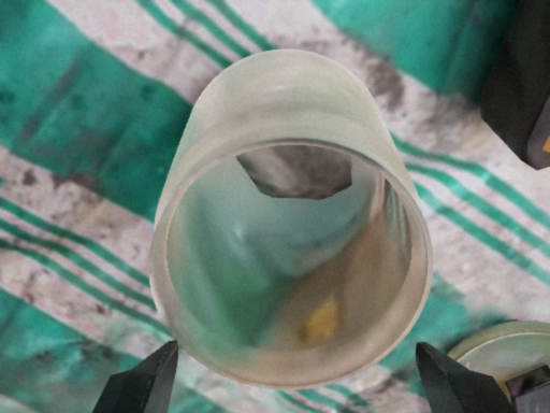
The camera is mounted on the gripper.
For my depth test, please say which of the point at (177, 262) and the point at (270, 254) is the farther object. point at (270, 254)
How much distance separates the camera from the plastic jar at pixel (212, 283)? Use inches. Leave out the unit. 12.2
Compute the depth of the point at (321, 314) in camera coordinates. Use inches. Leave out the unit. 12.0
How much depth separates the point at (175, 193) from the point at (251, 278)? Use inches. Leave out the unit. 4.4
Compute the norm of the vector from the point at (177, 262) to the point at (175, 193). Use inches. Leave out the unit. 2.9
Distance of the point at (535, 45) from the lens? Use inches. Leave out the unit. 11.4
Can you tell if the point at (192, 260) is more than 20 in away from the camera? no
